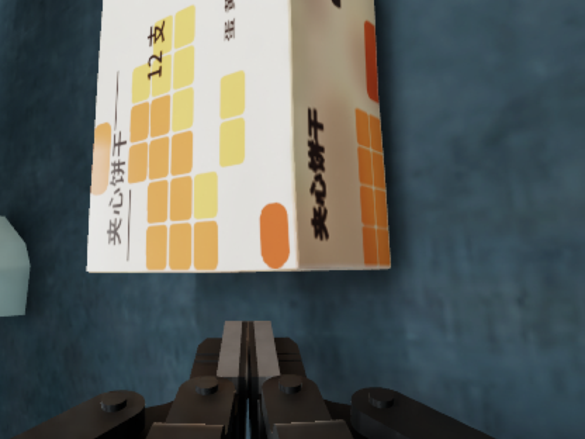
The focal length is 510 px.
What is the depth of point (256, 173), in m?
0.134
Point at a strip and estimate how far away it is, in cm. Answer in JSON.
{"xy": [14, 255], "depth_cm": 29.1}
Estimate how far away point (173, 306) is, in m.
0.218
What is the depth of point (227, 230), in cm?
13.8
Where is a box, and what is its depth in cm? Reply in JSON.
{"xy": [253, 54], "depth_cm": 14.1}
